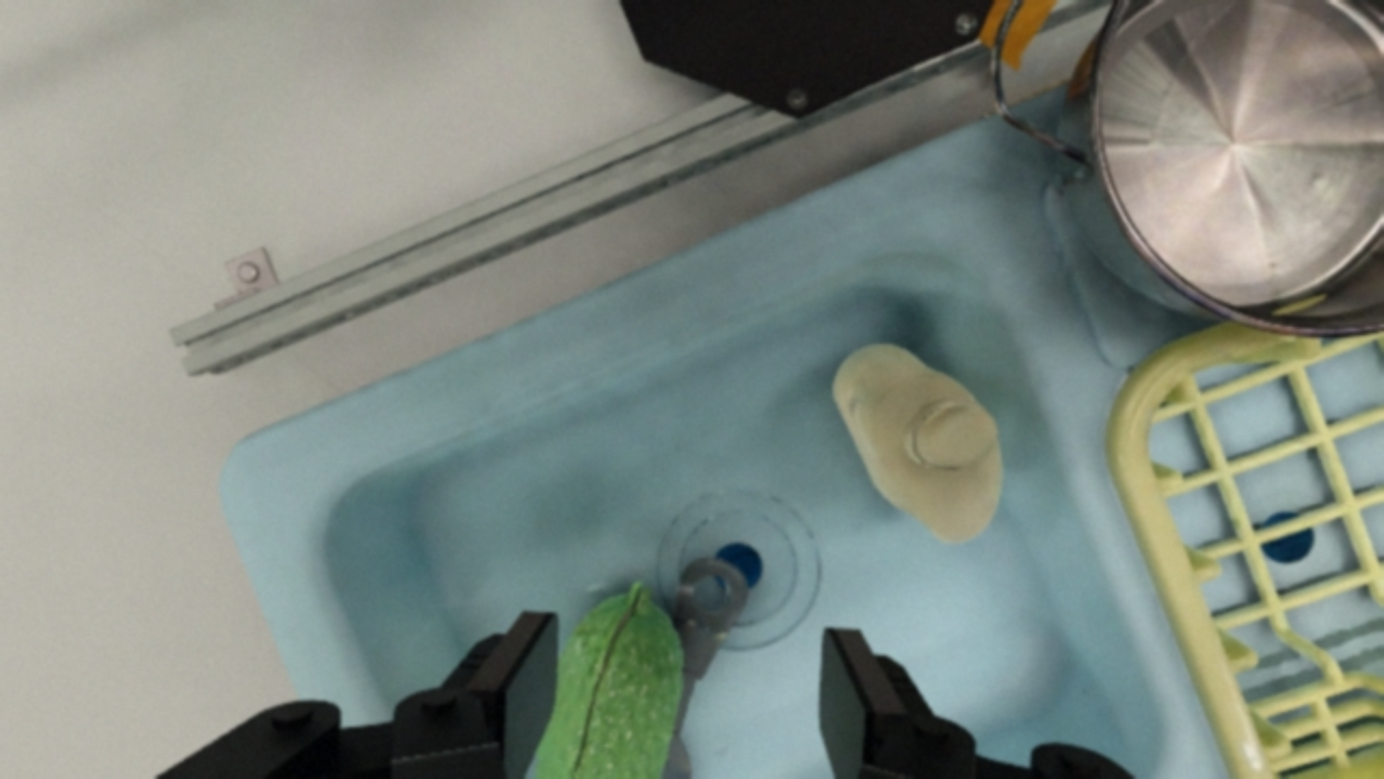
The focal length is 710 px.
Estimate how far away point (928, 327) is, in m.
0.240
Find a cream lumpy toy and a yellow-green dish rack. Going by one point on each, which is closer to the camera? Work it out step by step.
Cream lumpy toy: pixel (946, 427), depth ≈ 15.1 cm
Yellow-green dish rack: pixel (1242, 736), depth ≈ 18.1 cm
Compare the depths: 15.1 < 18.1
Closer: cream lumpy toy
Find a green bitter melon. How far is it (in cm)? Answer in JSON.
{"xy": [649, 667], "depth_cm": 22.5}
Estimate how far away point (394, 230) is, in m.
0.295
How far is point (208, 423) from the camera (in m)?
0.306
